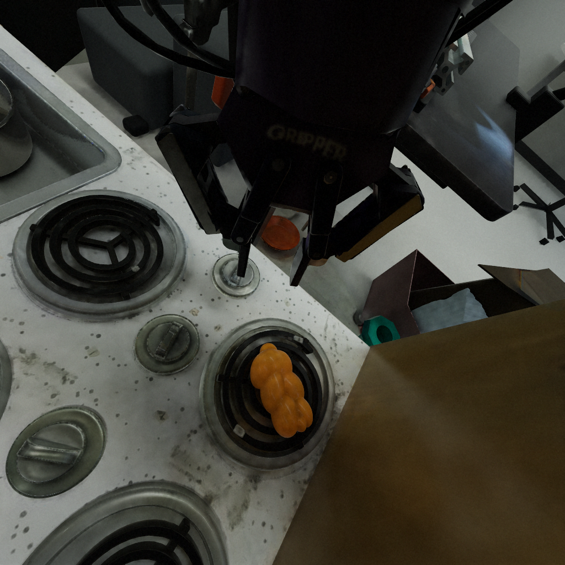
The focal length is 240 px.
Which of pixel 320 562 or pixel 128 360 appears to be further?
pixel 128 360

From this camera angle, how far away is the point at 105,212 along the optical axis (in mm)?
234

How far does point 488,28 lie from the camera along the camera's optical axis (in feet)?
2.694

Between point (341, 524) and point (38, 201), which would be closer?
point (341, 524)

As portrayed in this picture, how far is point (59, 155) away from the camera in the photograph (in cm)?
31.9

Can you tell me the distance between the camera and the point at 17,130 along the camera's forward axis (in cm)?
27.0

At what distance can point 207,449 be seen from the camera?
20.2 centimetres

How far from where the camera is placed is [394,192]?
0.124 meters

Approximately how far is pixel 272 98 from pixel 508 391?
7.54 inches

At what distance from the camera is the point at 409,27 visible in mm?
64

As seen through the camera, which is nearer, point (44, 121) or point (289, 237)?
point (44, 121)

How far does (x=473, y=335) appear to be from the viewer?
18.9 centimetres

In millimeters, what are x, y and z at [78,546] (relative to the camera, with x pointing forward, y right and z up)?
(156, -130, -168)

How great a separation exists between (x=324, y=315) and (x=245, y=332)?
4.09 inches

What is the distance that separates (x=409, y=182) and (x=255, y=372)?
0.176 meters

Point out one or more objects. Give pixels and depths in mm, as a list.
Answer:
- reddish-orange plate (280, 225): 1046 mm
- hob knob (36, 453): 152 mm

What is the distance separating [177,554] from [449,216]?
2.034 metres

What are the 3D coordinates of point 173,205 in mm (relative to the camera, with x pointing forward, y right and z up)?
(279, -125, 88)
